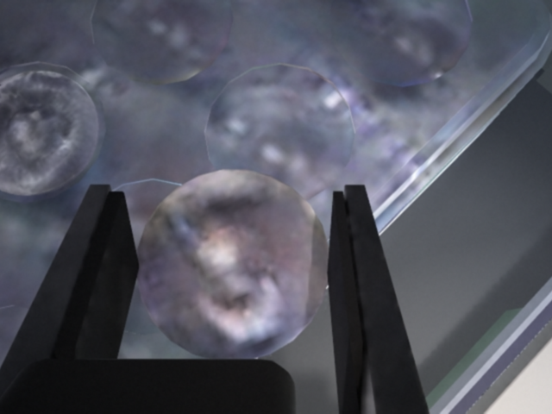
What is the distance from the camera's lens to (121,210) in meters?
0.12

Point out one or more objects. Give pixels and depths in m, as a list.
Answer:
- grey round cap (43,146): 0.207 m
- mottled round disc (233,250): 0.140 m

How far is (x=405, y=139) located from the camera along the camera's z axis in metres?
0.21

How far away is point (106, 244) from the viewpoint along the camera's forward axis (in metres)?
0.11

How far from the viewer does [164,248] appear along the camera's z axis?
0.463ft

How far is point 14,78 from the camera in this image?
213 millimetres

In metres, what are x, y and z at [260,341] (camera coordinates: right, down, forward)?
(-0.004, 0.030, 0.136)

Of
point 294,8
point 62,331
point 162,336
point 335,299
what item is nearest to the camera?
point 62,331

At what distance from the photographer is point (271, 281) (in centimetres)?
14.0

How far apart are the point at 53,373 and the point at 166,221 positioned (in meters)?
0.09

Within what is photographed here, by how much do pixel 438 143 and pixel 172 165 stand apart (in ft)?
0.30

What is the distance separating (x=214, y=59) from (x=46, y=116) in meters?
0.06

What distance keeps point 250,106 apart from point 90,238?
4.24 inches

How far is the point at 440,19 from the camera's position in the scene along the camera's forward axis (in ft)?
0.71

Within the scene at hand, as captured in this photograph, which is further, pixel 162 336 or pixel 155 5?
pixel 155 5

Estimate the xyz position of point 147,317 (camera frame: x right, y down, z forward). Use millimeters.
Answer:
(-41, 35, 195)

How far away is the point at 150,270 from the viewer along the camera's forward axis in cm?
14.0
